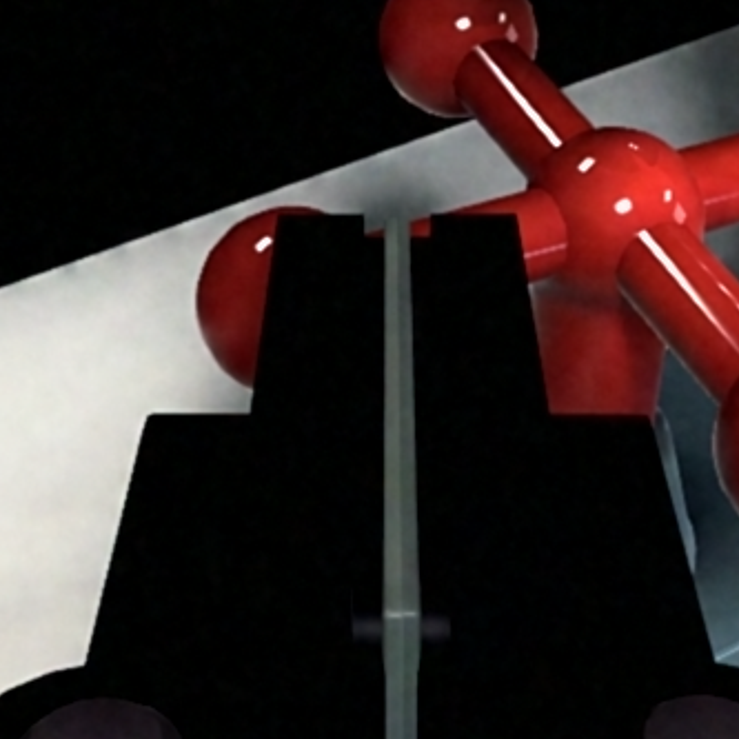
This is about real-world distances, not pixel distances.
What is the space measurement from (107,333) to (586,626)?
0.121 metres

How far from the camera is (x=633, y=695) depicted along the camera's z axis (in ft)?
0.215

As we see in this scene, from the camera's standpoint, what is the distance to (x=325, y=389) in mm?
80

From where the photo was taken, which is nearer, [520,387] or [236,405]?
[520,387]

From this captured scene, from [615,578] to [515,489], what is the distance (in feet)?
0.035

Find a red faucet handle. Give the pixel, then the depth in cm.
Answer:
[589, 191], 11.3 cm

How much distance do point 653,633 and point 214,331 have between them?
0.133ft

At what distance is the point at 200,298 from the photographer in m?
0.109

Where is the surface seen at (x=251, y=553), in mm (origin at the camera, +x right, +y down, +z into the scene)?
(-5, 7, 69)

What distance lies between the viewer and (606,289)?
116mm

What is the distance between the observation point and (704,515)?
146 mm

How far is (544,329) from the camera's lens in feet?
0.402

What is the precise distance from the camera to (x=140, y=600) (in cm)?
7.9

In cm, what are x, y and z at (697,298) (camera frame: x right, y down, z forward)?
(2.1, -0.5, 10.8)

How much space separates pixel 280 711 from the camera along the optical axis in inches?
2.69
